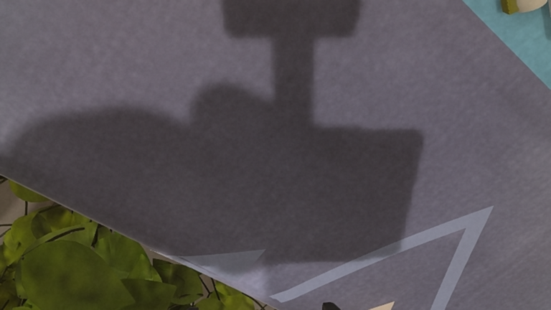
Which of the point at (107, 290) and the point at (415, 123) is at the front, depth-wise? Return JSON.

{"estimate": "point at (415, 123)"}

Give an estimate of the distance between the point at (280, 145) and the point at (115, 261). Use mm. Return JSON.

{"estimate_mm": 227}

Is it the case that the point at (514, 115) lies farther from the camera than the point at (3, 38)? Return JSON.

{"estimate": true}

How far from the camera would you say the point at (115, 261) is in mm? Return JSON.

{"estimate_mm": 315}

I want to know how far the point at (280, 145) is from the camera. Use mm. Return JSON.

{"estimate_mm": 154}

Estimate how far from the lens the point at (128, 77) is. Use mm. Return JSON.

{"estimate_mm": 137}

